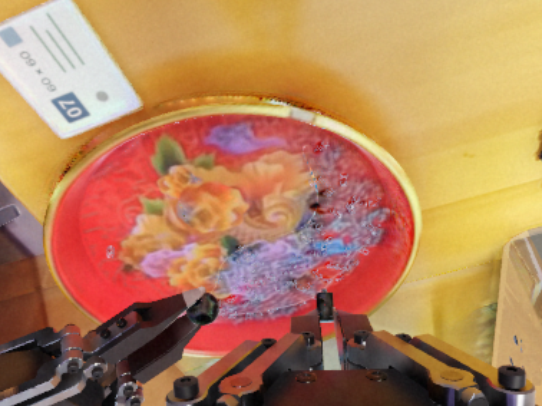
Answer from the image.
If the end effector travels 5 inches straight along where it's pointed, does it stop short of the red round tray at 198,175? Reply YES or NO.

NO.

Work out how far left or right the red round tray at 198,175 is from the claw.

About 7.0 centimeters left.

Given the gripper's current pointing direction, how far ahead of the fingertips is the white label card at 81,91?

Estimated 1.3 centimeters.

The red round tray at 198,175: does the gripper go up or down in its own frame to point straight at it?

Shift up.

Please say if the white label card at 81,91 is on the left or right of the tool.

The white label card at 81,91? left.

